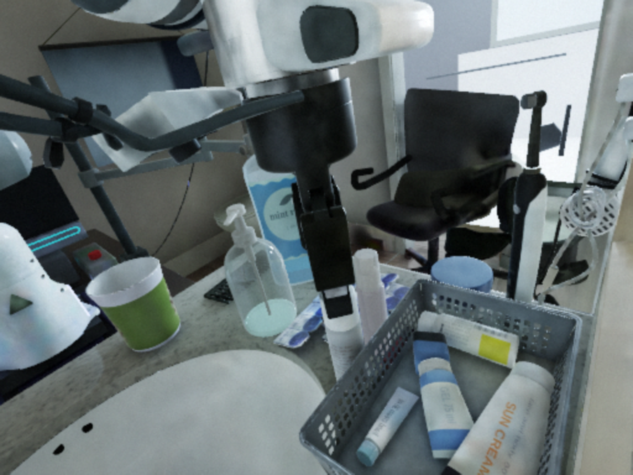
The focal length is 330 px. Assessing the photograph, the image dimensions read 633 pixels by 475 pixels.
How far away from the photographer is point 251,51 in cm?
17.8

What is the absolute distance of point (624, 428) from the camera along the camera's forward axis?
0.14 meters

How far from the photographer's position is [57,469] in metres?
0.39

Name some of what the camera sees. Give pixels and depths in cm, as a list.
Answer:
- grey basket (413, 455): 27.5 cm
- white green mug (145, 295): 42.5 cm
- clear bottle (271, 293): 40.9 cm
- office chair (439, 123): 169.6 cm

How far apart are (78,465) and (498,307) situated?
1.733ft

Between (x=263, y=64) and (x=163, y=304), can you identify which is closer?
(x=263, y=64)

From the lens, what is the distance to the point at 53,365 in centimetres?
60.2

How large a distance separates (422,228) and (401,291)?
3.552ft

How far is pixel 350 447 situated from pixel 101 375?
0.34m

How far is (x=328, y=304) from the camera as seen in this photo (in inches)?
10.22

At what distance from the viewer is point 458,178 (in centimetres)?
149.4

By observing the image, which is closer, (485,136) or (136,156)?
(136,156)

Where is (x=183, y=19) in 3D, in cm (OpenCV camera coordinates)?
(-9.6, -15.7, 23.8)

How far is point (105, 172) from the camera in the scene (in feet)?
2.87

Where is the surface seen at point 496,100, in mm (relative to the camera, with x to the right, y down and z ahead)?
(762, -579, 1400)

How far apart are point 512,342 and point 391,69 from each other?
175.6cm

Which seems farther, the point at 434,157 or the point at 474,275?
the point at 434,157

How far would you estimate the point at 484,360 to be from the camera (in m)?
0.34
